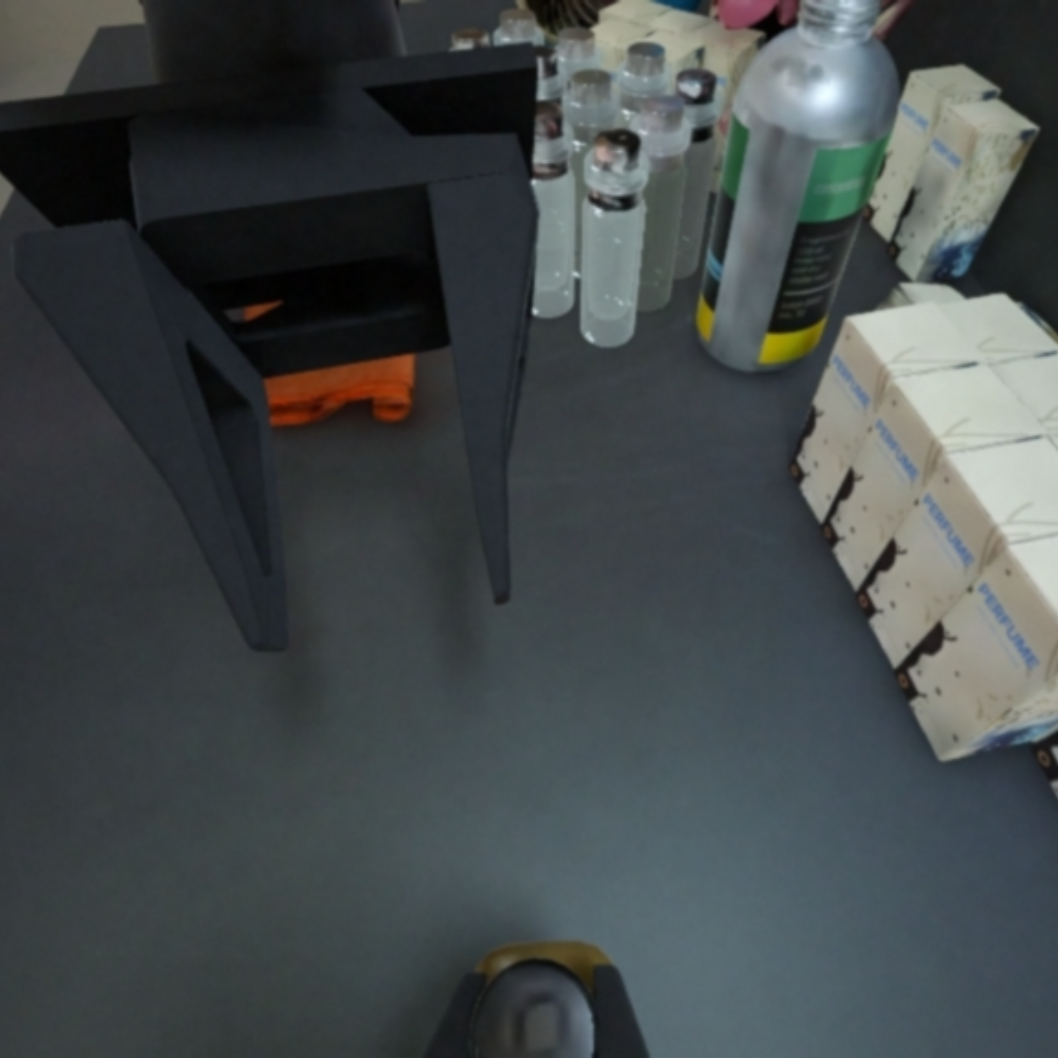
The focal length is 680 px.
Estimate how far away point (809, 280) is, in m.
0.331
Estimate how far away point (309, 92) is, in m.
0.125
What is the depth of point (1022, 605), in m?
0.199
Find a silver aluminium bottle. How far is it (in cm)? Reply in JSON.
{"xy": [772, 186], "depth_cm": 29.9}
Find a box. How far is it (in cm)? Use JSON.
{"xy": [1001, 157], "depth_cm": 37.2}
